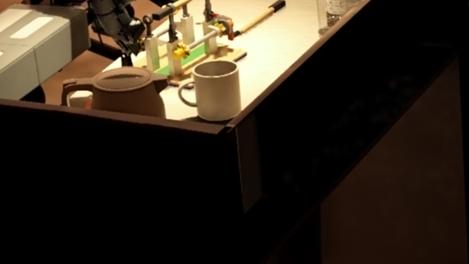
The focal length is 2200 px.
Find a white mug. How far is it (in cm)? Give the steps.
Position in the image: (225, 75)
Endpoints: (177, 92), (240, 88)
Span in pixels = √((240 - 177)² + (92 - 88)²) = 63 px
Real span ≈ 11.9 cm
Depth = focal length × real span / span in pixels = 2200 × 11.9 / 63 = 415.6 cm
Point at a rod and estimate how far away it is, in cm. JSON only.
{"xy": [280, 2], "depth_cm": 473.6}
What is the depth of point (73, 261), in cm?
399.5
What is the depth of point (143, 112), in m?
3.928
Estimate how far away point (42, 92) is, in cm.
474.8
